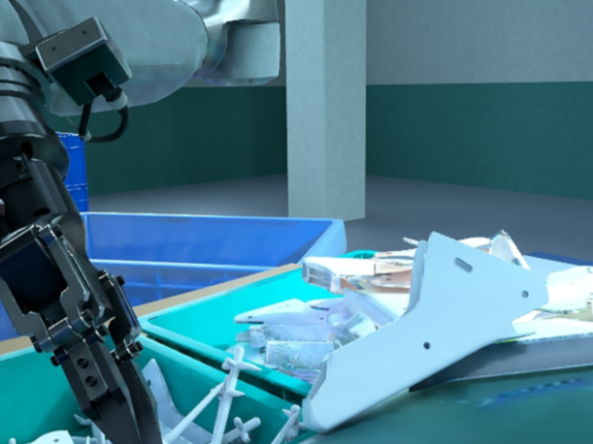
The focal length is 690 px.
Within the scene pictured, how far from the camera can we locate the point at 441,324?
1.198ft

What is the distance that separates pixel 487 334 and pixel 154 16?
0.382 meters

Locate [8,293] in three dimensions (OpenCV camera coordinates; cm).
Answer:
(-13.6, 3.4, 32.7)

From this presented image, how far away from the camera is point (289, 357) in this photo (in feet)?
1.724

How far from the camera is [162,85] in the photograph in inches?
23.60

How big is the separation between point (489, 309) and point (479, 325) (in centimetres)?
1.1

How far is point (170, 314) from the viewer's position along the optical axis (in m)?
0.630

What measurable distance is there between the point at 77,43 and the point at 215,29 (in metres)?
0.271

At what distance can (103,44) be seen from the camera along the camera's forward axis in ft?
1.319

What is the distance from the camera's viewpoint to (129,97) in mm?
578

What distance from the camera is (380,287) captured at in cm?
55.6

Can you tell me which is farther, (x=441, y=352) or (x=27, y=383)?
(x=27, y=383)

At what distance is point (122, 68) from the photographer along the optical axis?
424mm

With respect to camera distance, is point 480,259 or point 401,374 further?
point 480,259

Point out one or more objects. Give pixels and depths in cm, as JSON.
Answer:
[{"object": "loose sprue", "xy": [192, 416], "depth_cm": 43.0}]

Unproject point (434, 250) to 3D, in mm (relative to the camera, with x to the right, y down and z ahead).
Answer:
(75, 16, 377)

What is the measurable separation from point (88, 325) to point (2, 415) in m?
0.260

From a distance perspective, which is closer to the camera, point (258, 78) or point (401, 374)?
point (401, 374)
